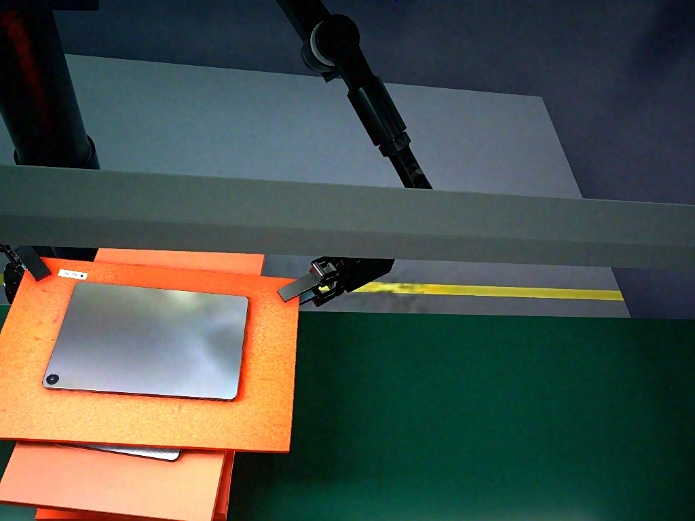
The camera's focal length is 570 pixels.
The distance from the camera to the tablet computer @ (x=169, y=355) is 797 mm.
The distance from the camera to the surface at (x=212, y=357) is 805 mm.
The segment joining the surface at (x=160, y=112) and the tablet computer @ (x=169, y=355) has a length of 1977 mm.
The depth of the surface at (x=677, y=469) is 1105 mm.
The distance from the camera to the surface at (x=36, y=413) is 734 mm.
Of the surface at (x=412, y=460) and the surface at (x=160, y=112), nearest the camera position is the surface at (x=412, y=460).
